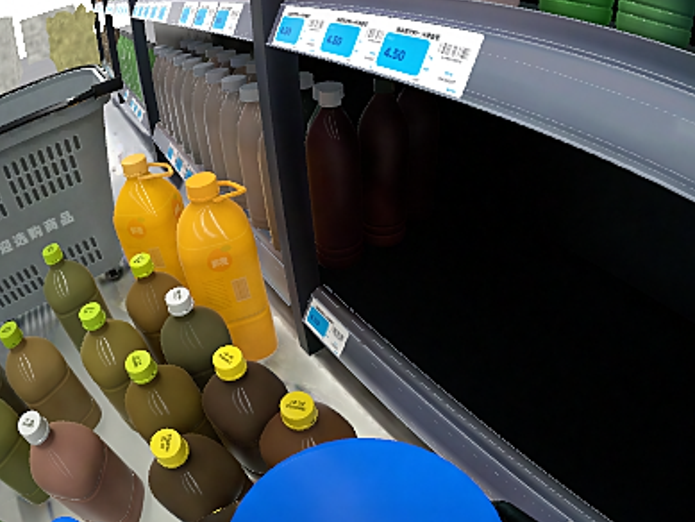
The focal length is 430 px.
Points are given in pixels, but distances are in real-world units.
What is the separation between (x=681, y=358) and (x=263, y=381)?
1.730 ft

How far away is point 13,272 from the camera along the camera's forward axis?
0.633 m

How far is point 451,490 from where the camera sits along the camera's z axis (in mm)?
56

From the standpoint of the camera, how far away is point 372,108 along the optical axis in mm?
545

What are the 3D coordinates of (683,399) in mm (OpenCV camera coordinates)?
(404, 181, 400)

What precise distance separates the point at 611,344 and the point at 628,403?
0.095 metres

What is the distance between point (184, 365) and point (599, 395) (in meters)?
0.485

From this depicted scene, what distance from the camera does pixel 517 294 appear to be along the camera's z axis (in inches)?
22.64

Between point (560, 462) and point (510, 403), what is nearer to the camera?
point (560, 462)

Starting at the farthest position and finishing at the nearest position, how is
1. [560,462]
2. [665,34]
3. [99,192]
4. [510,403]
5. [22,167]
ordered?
1. [99,192]
2. [22,167]
3. [510,403]
4. [560,462]
5. [665,34]

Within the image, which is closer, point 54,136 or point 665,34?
point 665,34

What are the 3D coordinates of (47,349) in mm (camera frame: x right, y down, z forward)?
(-394, 120, 468)

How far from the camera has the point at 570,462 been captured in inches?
14.70

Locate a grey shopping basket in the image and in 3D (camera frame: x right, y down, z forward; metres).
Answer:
(47, 127), at (-0.464, -0.189, 0.531)

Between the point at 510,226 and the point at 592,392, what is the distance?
1.135 feet

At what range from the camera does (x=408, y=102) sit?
59.6cm

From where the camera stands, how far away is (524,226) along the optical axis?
0.702 meters

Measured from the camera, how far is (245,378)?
1.361 ft
